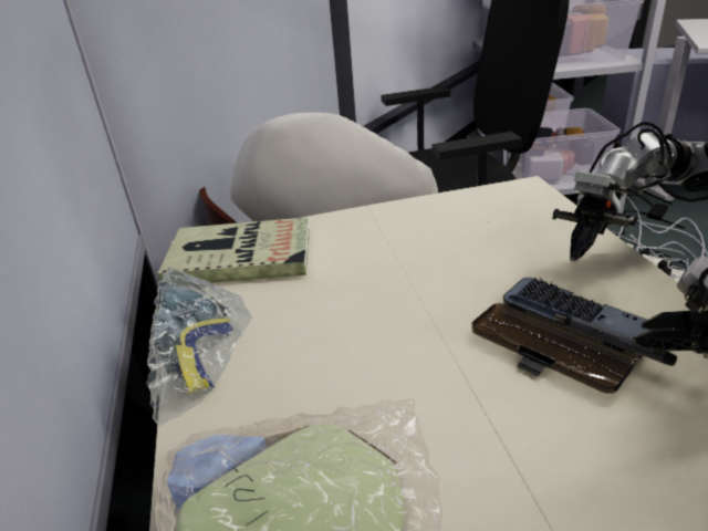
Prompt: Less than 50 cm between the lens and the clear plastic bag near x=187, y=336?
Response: No

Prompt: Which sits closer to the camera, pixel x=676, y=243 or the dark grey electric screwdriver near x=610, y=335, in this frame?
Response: The dark grey electric screwdriver near x=610, y=335

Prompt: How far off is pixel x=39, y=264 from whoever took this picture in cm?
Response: 66.1 cm

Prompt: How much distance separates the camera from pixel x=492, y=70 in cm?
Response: 200.5 cm

